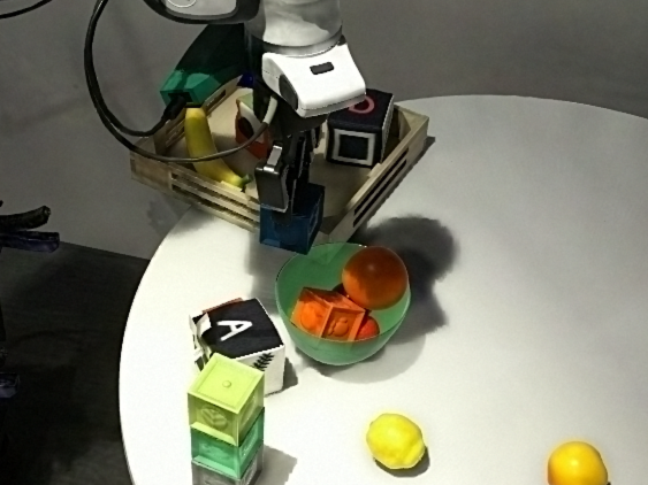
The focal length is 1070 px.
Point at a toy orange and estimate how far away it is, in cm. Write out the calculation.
Position in the image: (368, 284)
Edge pixels: (352, 255), (399, 301)
Apparent span = sqrt((399 - 352)**2 + (301 - 255)**2) = 66 px
Real span ~ 7.2 cm
Distance = focal length * real span / apparent span = 1070 * 7.2 / 66 = 116.7 cm
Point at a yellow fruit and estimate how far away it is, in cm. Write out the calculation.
Position in the image: (587, 482)
Edge pixels: (546, 471), (607, 471)
Apparent span = 607 - 546 = 61 px
Real span ~ 6.0 cm
Distance = focal length * real span / apparent span = 1070 * 6.0 / 61 = 105.2 cm
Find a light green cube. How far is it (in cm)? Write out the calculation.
Position in the image: (237, 400)
Edge pixels: (209, 435), (240, 363)
Apparent span = sqrt((240 - 209)**2 + (435 - 363)**2) = 78 px
Real span ~ 7.4 cm
Distance = focal length * real span / apparent span = 1070 * 7.4 / 78 = 101.5 cm
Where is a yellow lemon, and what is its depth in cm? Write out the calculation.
Position in the image: (399, 431)
Edge pixels: (370, 423), (421, 459)
Apparent span = sqrt((421 - 370)**2 + (459 - 423)**2) = 62 px
Real span ~ 6.3 cm
Distance = focal length * real span / apparent span = 1070 * 6.3 / 62 = 108.7 cm
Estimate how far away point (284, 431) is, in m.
1.151
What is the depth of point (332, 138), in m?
1.440
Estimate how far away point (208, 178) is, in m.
1.367
